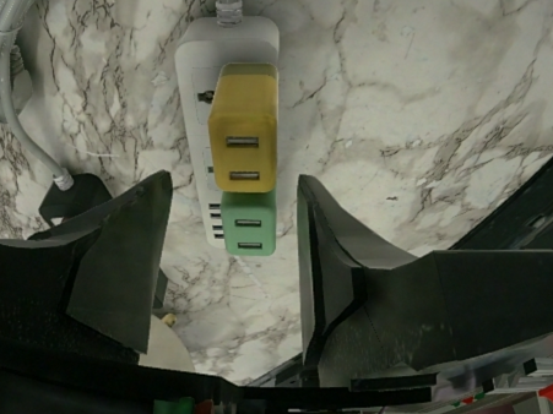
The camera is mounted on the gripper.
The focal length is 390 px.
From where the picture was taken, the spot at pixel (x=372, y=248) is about 0.083 m away.
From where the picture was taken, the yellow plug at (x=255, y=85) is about 0.151 m away.
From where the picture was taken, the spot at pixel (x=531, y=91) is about 0.204 m away.
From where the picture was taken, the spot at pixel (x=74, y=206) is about 0.246 m away.
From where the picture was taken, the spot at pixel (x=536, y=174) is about 0.260 m away.
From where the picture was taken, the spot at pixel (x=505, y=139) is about 0.234 m away.
